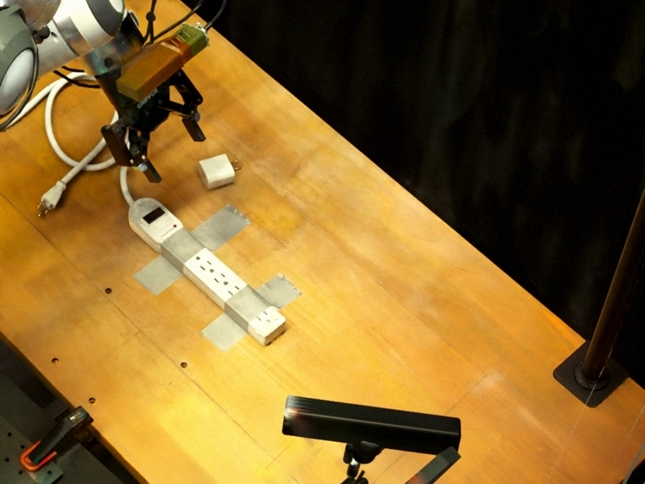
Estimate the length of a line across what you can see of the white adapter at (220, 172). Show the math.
Physical size ≈ 4.4 cm
Edges: (216, 156), (224, 184)
Size in pixels = √((224 − 216)² + (184 − 156)²) = 29 px
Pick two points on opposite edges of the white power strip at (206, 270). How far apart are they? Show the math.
Physical size ≈ 8.3 cm
Edges: (191, 257), (232, 295)
Size in pixels = √((232 − 191)² + (295 − 257)²) = 56 px
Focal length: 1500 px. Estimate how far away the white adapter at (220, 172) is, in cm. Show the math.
Depth = focal length × physical size / size in pixels = 1500 × 4.4 / 29 = 227.6 cm
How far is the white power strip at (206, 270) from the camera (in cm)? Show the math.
Depth = focal length × physical size / size in pixels = 1500 × 8.3 / 56 = 222.3 cm
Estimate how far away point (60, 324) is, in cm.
205.6
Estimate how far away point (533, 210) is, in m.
2.11
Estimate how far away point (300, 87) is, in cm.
237.8
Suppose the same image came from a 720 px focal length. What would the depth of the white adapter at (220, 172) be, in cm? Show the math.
Depth = focal length × physical size / size in pixels = 720 × 4.4 / 29 = 109.2 cm
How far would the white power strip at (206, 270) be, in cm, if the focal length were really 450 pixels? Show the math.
Depth = focal length × physical size / size in pixels = 450 × 8.3 / 56 = 66.7 cm
